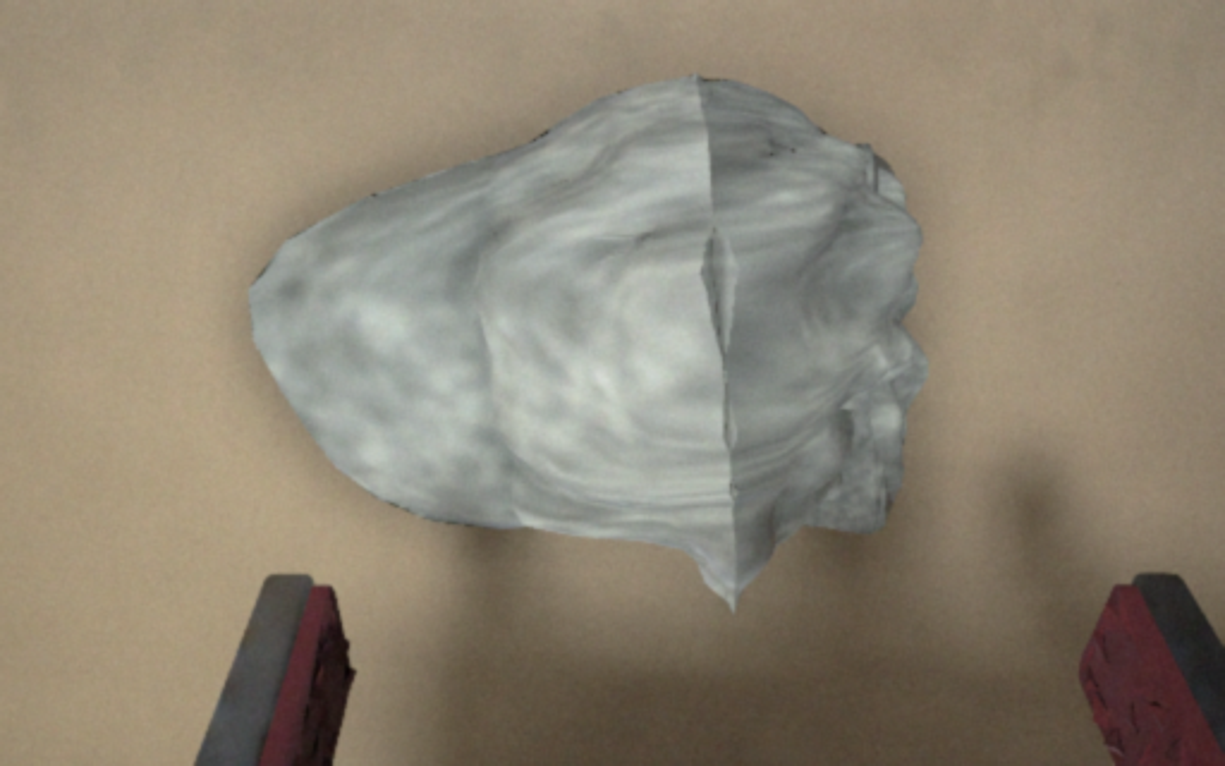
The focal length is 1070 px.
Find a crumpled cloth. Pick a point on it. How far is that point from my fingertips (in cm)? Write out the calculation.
Where the fingertips would meet: pixel (719, 629), depth ≈ 12.5 cm
Crumpled cloth: pixel (630, 312), depth ≈ 14.2 cm
Ahead = object depth − fingertip depth = 14.2 − 12.5 = 1.7 cm
Right of the fingertips ≈ -1.0 cm
Down from the fingertips ≈ -3.8 cm
Total distance = √(ahead² + right² + down²) = √(1.7² + (-1.0)² + (-3.8)²) = 4.3 cm
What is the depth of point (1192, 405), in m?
0.198
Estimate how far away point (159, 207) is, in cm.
17.7
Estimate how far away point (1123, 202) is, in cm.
19.0
